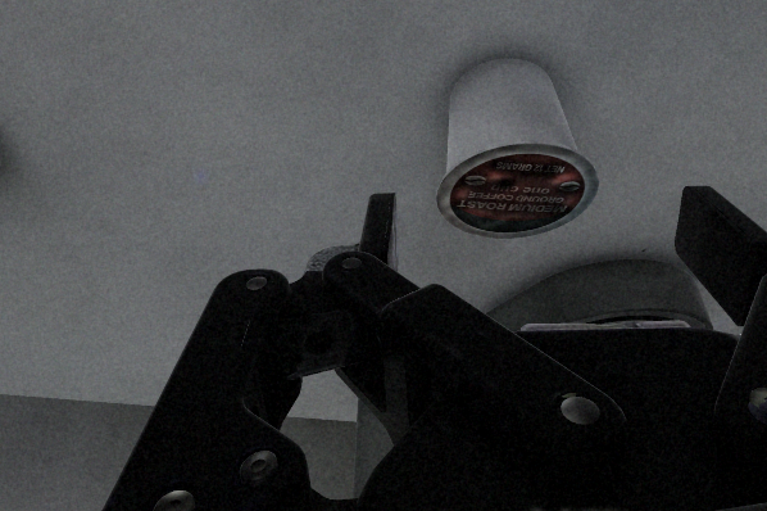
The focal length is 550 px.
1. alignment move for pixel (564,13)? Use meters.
0.011 m to the right, 0.053 m up
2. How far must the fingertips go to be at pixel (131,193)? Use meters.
around 0.174 m
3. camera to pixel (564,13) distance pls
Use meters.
around 0.173 m
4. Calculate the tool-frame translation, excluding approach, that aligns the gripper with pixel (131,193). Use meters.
0.160 m to the left, 0.025 m down
